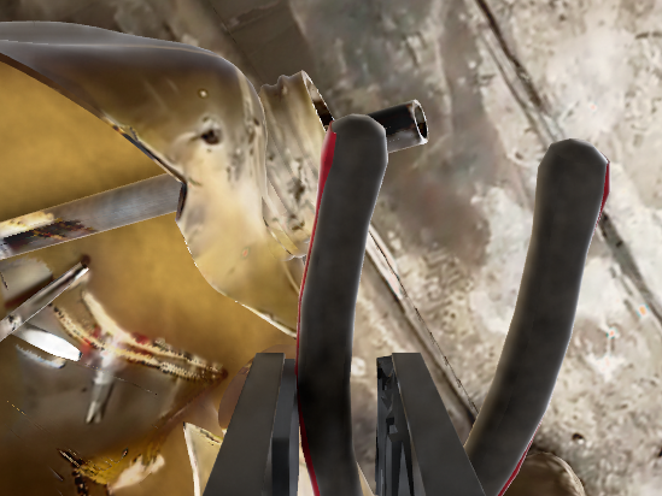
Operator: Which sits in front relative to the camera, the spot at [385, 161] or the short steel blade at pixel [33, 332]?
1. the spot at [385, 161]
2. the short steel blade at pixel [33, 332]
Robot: 1
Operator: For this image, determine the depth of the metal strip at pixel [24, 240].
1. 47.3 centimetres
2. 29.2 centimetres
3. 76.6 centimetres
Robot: 2
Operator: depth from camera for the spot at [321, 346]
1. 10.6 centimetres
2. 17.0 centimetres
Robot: 2
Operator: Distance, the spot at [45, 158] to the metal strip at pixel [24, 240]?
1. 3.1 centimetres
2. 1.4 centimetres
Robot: 1
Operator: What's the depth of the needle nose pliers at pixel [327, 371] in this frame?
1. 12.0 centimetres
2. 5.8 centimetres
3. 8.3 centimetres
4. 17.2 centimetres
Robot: 4
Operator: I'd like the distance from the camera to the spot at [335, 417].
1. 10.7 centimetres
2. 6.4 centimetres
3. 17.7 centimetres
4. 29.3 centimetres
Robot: 3
